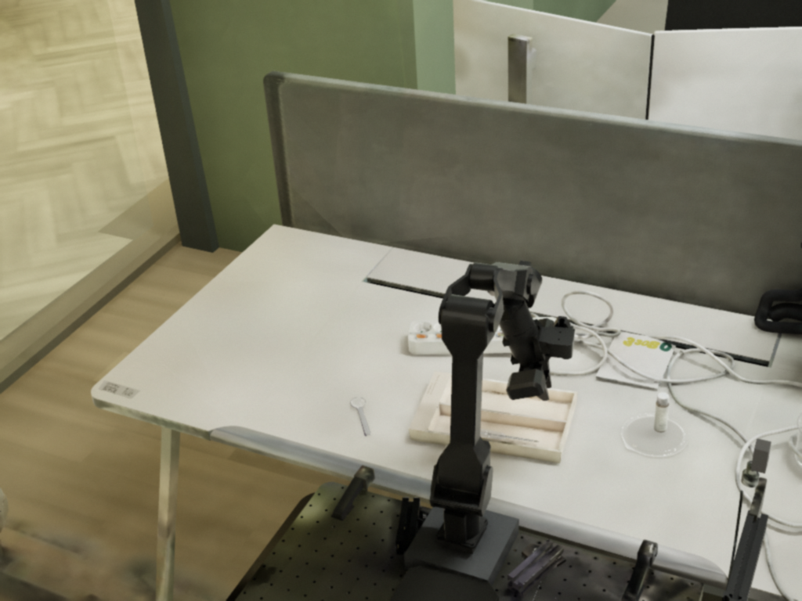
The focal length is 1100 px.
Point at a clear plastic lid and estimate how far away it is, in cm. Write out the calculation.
Location: (639, 439)
Endpoints: (622, 428), (687, 442)
Apparent size = √((687 - 622)² + (442 - 428)²) = 66 px
Real size ≈ 12.0 cm
Distance = focal length · real size / apparent size = 1100 · 12.0 / 66 = 200.0 cm
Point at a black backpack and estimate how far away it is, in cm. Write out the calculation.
Location: (760, 320)
Endpoints: (778, 289), (778, 333)
Apparent size = 333 - 289 = 44 px
Real size ≈ 9.0 cm
Distance = focal length · real size / apparent size = 1100 · 9.0 / 44 = 225.0 cm
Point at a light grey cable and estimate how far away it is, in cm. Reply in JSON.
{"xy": [608, 331], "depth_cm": 229.1}
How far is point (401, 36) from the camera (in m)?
3.324
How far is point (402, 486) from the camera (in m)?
1.960
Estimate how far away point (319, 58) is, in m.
3.497
